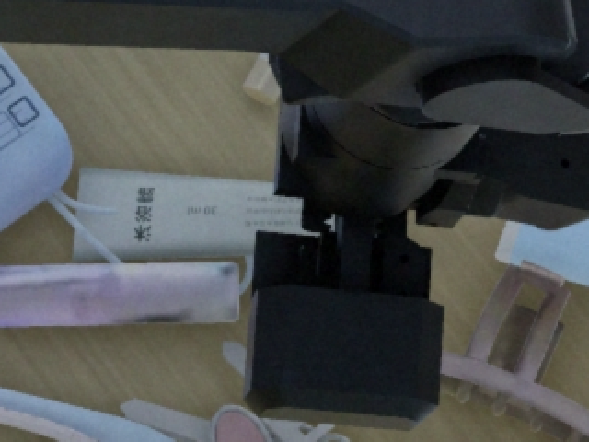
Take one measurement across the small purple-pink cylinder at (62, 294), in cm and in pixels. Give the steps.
Real size: about 2.2 cm
Edge pixels: (62, 265), (63, 325)
Size in pixels = sqrt((63 - 62)^2 + (325 - 265)^2) = 60 px
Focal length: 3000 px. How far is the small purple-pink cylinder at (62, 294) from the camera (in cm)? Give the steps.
Distance = focal length * real size / size in pixels = 3000 * 2.2 / 60 = 110.0 cm
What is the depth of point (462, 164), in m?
0.940
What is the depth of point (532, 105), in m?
0.845
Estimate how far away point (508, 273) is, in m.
1.067
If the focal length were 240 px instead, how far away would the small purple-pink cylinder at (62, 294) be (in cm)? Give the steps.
Distance = focal length * real size / size in pixels = 240 * 2.2 / 60 = 8.8 cm
